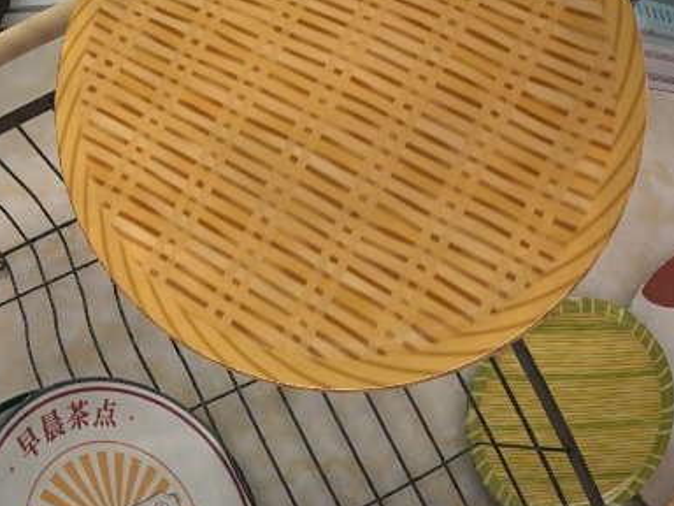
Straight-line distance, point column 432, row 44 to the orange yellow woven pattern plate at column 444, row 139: 0.028 m.
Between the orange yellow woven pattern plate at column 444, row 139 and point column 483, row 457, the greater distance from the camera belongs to point column 483, row 457.
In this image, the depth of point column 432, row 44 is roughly 0.150 m.
